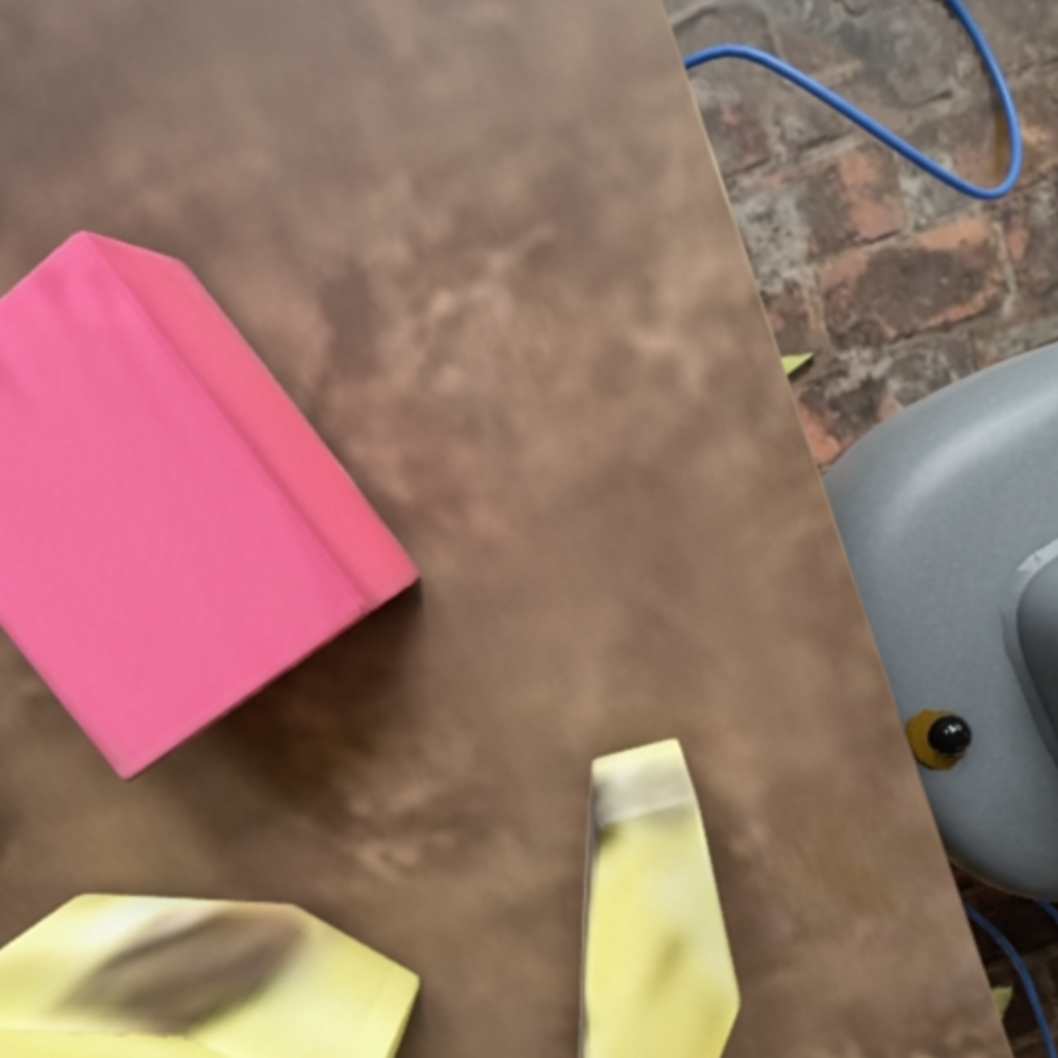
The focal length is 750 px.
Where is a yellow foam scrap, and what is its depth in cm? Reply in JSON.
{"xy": [660, 912], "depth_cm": 16.7}
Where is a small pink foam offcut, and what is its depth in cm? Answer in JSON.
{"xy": [235, 549], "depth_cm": 15.0}
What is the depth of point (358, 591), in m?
0.151
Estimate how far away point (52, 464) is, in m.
0.149
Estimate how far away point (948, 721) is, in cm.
70.7
